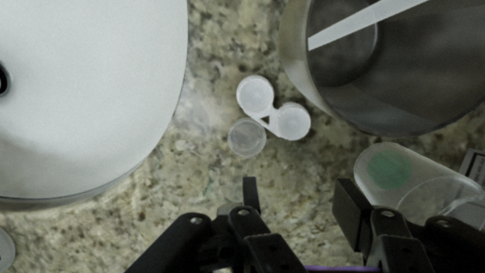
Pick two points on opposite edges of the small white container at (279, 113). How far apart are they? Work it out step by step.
True span ≈ 6.0 cm
Edges: (239, 83), (306, 134)
Span in the image = √((306 − 239)² + (134 − 83)²) = 84 px
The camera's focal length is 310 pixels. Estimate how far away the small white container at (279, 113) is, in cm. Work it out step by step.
Depth = focal length × true span ÷ span in the image = 310 × 6.0 ÷ 84 = 22.1 cm
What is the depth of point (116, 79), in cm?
36.0
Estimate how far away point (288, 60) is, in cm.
14.7
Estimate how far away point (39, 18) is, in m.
0.358
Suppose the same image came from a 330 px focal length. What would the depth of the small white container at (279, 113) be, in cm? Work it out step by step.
Depth = focal length × true span ÷ span in the image = 330 × 6.0 ÷ 84 = 23.6 cm
